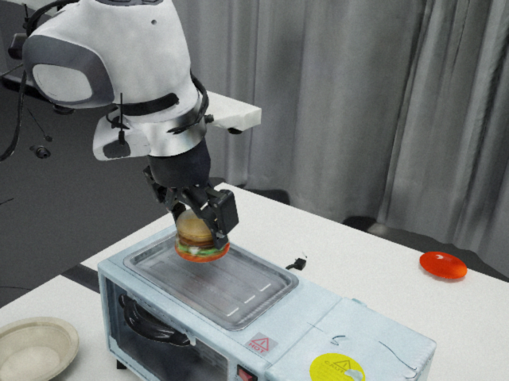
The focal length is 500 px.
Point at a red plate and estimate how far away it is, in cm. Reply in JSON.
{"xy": [433, 263], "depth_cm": 112.5}
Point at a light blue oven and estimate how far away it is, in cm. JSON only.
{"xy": [157, 338], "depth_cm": 62.8}
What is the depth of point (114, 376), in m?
0.803
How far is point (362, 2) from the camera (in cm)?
224.3
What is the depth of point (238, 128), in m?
0.606
